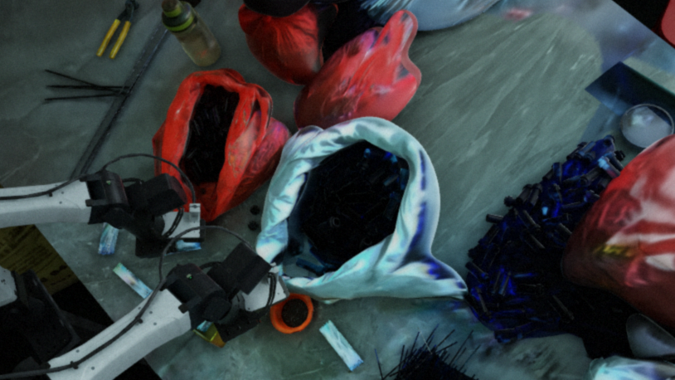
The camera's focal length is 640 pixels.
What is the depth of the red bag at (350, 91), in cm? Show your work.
Physical span ≈ 27.7 cm
Edges: (296, 125), (408, 57)
Apparent span = √((408 - 296)² + (125 - 57)²) = 131 px
Distance from the camera = focal length × physical span / apparent span = 640 × 27.7 / 131 = 135.3 cm
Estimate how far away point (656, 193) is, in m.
1.074
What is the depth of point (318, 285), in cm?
113.5
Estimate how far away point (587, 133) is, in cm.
128.5
